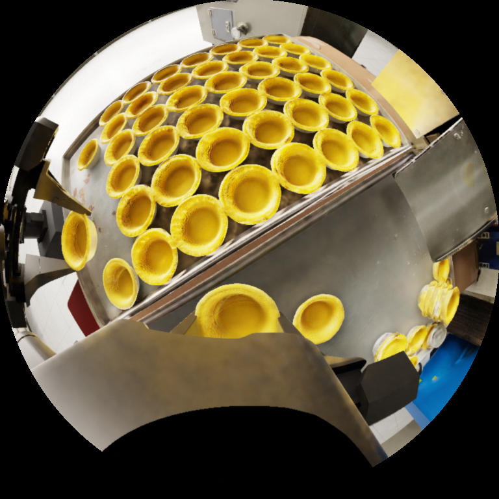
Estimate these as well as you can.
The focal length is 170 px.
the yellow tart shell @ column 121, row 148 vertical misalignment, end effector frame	Up: 17.8 cm.
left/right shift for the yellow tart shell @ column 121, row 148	Left: 19.5 cm.
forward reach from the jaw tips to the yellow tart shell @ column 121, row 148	13.1 cm.
